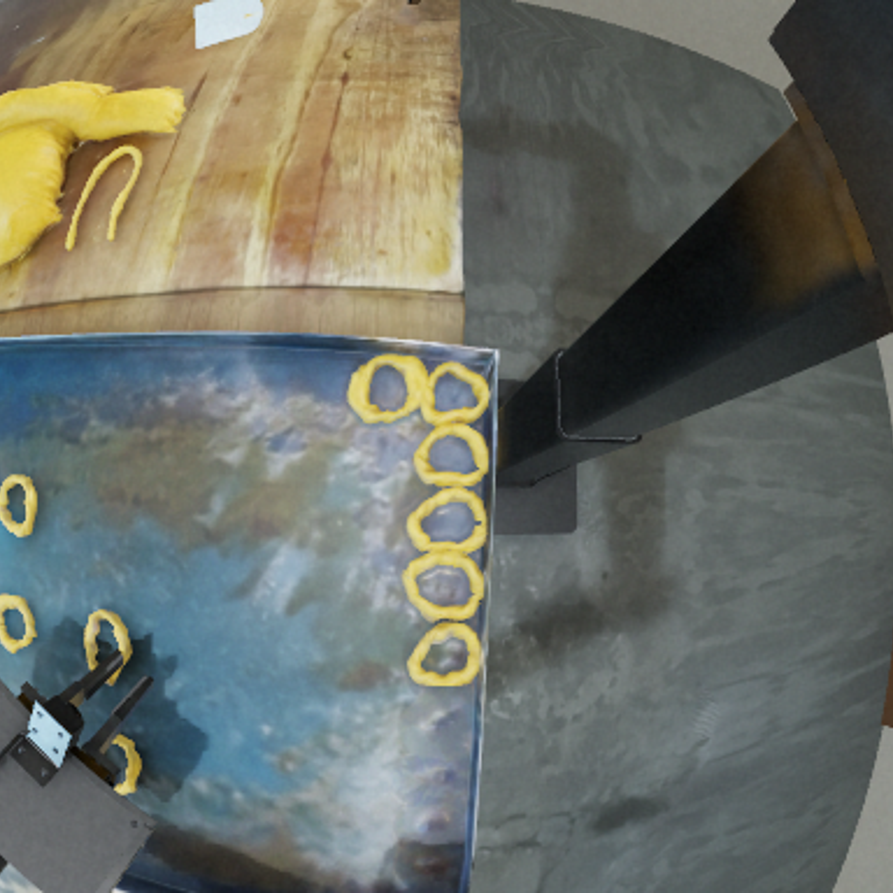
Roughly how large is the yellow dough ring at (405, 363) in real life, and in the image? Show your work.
Actual size ≈ 5.7 cm
Edges: (349, 388), (423, 388)
Apparent size = 423 − 349 = 74 px
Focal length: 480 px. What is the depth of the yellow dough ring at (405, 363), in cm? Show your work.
Depth = focal length × actual size ÷ apparent size = 480 × 5.7 ÷ 74 = 37.0 cm
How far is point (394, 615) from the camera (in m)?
0.350
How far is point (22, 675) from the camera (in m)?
0.289
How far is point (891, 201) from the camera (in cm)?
16.4
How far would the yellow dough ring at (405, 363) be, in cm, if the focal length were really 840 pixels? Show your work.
Depth = focal length × actual size ÷ apparent size = 840 × 5.7 ÷ 74 = 64.7 cm
